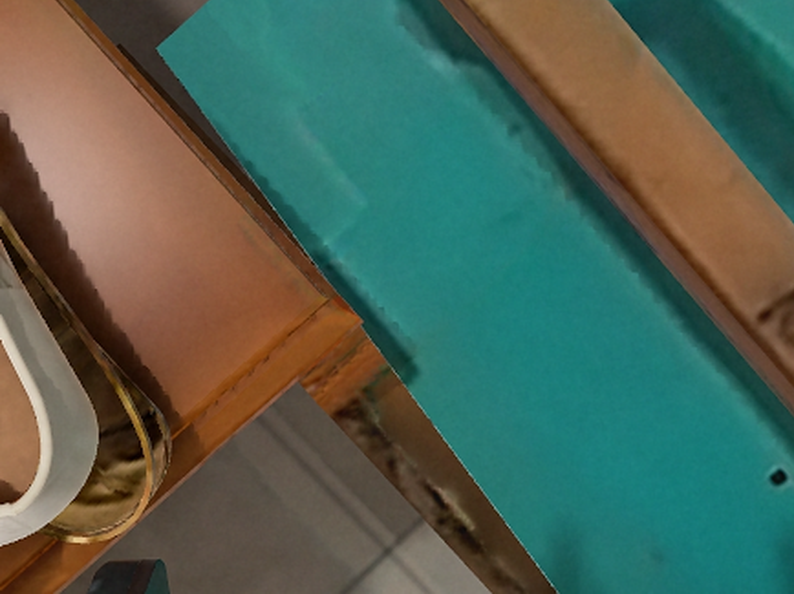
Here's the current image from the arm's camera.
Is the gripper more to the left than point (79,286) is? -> No.
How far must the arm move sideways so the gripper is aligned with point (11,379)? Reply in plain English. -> The lateral shift required before the jaws line up with point (11,379) is 156 mm to the left.
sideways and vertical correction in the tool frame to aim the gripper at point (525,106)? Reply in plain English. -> The in-plane displacement from the gripper axis to point (525,106) amounts to 21 mm to the right and 105 mm down.
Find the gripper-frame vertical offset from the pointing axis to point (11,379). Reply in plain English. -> The up/down offset of point (11,379) from the tool axis, in gripper coordinates, is 105 mm down.
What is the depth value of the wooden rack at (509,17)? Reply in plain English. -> The z-distance from the camera to the wooden rack at (509,17) is 353 mm.
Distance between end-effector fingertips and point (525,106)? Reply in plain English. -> Distance from the fingertips to point (525,106): 449 mm.
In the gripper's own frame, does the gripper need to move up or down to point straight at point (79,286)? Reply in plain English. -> To aim directly at point (79,286), the end effector must shift, in its own frame, down.
